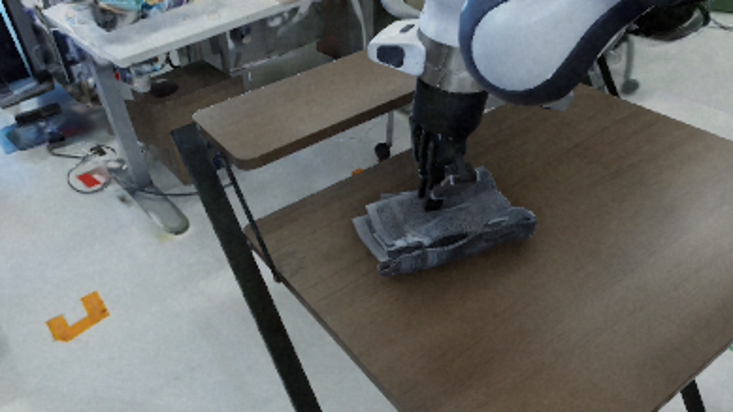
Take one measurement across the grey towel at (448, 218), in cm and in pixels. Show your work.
Physical size ≈ 18.1 cm
Edges: (363, 243), (508, 201)
Size in the image = √((508 - 363)² + (243 - 201)²) = 151 px
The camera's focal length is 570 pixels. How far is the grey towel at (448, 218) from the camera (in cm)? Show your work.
Distance = focal length × physical size / size in the image = 570 × 18.1 / 151 = 68.3 cm
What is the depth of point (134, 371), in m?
1.435
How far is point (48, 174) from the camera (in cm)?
220.3
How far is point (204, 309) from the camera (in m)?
1.580
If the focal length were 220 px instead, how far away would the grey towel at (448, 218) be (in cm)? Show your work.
Distance = focal length × physical size / size in the image = 220 × 18.1 / 151 = 26.4 cm
